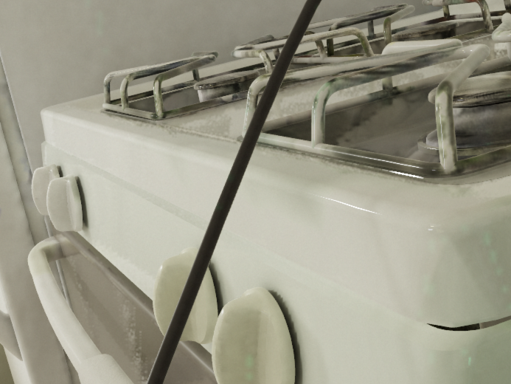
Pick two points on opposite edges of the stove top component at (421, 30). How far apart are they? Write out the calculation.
Physical size ≈ 6.4 cm
Endpoints: (393, 36), (458, 23)
Size in pixels = √((458 - 393)² + (36 - 23)²) = 66 px
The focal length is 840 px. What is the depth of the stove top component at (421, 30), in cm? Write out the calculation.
Distance from the camera = focal length × physical size / size in pixels = 840 × 6.4 / 66 = 81.5 cm
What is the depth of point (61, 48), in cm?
97.0
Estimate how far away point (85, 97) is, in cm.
99.0
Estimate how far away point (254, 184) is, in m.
0.372
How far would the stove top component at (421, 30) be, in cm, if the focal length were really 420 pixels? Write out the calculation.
Distance from the camera = focal length × physical size / size in pixels = 420 × 6.4 / 66 = 40.7 cm
